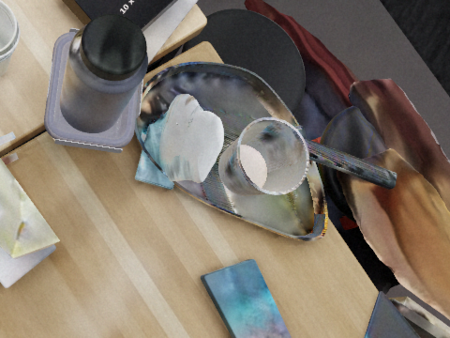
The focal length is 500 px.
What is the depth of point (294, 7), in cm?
209.4
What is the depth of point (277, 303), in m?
0.779
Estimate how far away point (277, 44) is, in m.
1.095
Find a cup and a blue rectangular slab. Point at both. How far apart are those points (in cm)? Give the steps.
Cup: pixel (274, 151), depth ≈ 78.5 cm
Blue rectangular slab: pixel (231, 289), depth ≈ 74.2 cm
Difference across the image ≈ 22.0 cm
Depth difference = 78.5 - 74.2 = 4.3 cm
Straight-line distance = sqrt(difference across the image^2 + depth difference^2) = sqrt(22.0^2 + 4.3^2) = 22.4 cm
